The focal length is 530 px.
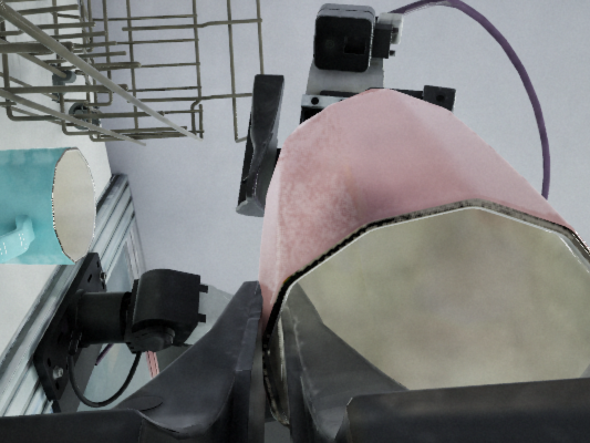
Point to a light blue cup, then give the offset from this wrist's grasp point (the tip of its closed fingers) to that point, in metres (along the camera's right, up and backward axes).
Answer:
(6,187), offset (-0.178, 0.036, -0.197)

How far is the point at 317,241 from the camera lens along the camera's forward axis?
0.111 metres

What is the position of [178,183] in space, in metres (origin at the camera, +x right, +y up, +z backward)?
(-0.200, 0.065, -0.908)

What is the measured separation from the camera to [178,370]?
87 mm

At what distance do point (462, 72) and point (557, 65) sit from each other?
150mm

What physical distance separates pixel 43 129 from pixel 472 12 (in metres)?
0.457

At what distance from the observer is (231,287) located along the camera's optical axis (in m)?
1.023

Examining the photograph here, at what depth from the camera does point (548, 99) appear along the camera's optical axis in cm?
86.0

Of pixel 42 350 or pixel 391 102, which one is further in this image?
pixel 42 350

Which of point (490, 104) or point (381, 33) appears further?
point (490, 104)

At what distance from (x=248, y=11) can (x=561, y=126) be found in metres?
0.544

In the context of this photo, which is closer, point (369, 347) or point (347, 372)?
point (347, 372)

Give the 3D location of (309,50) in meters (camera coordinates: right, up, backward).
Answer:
(0.022, 0.260, -0.805)

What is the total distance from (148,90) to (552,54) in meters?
0.614

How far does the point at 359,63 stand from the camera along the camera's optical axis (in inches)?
15.29

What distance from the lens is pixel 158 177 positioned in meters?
0.901

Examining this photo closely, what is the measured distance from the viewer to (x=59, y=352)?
1.909 feet

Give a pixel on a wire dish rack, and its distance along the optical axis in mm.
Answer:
(86, 115), 429 mm

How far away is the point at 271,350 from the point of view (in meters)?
0.129
